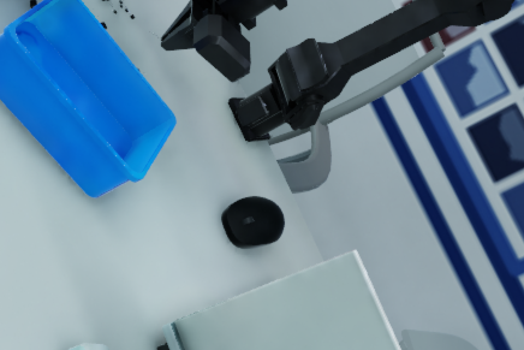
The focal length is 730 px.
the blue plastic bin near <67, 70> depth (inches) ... 28.2
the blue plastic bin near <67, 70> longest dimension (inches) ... 7.5
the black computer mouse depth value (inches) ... 32.5
